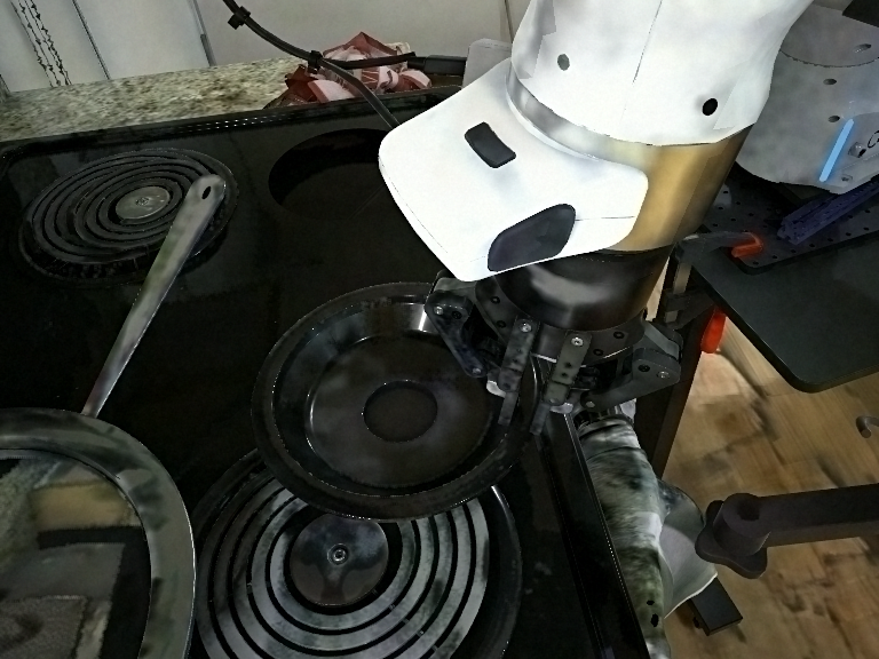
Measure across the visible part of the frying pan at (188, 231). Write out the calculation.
Physical size ≈ 20.5 cm
Edge pixels: (94, 417), (215, 175)
Size in the image = √((215 - 94)² + (417 - 175)²) = 271 px
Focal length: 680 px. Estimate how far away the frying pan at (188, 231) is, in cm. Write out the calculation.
Depth = focal length × physical size / size in the image = 680 × 20.5 / 271 = 51.4 cm
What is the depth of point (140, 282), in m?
0.636
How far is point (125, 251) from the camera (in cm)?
65.1
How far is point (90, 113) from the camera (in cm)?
98.2
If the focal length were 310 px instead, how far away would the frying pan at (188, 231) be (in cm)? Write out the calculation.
Depth = focal length × physical size / size in the image = 310 × 20.5 / 271 = 23.5 cm
